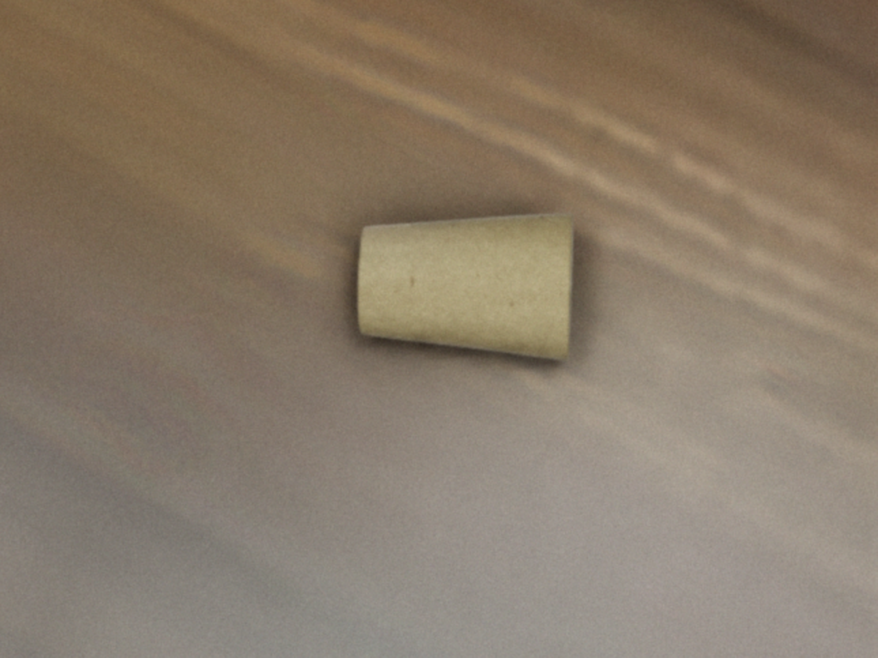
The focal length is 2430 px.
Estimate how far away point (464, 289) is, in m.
0.344
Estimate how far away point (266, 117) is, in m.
0.370
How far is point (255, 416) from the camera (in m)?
0.359
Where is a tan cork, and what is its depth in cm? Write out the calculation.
Pixel: (497, 270)
Opposite edges: (358, 286), (571, 286)
Span in pixels = 571 - 358 = 213 px
True span ≈ 3.1 cm
Distance from the camera = focal length · true span / span in pixels = 2430 · 3.1 / 213 = 35.4 cm
